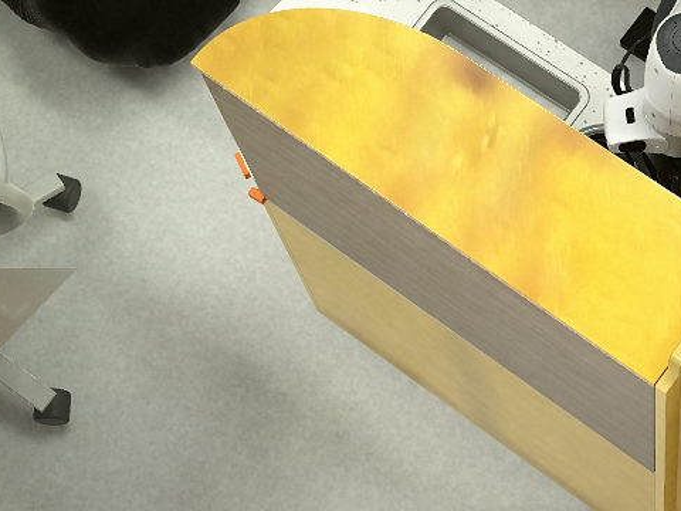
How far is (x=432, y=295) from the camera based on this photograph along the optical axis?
2.69m

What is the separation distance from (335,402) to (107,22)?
2.186 feet

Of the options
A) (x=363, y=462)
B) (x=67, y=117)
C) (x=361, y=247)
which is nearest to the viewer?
(x=361, y=247)

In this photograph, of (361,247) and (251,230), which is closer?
(361,247)

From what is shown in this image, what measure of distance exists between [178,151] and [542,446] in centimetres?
81.9

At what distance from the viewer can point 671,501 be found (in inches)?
113.53

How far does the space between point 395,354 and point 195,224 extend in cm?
42.5

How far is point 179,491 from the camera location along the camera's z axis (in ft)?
11.04

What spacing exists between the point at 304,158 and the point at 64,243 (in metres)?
1.08

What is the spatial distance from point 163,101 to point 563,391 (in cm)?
114.6

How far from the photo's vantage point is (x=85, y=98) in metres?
3.59

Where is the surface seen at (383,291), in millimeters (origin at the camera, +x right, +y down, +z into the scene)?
(56, 47, 2904)

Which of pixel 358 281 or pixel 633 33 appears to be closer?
pixel 358 281

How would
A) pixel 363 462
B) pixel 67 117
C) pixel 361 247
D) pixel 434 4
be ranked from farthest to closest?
pixel 67 117
pixel 363 462
pixel 434 4
pixel 361 247

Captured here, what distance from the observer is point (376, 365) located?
133.19 inches

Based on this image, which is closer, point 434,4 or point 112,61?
point 434,4

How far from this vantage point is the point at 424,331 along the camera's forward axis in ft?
9.68

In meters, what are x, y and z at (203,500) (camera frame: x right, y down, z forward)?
(-0.206, 0.368, 3.355)

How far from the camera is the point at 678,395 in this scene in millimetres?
2382

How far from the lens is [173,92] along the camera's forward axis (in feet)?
11.71

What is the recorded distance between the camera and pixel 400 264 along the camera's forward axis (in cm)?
266.0

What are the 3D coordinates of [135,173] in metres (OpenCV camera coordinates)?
(-0.325, -0.129, 3.534)

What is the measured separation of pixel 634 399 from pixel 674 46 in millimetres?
386
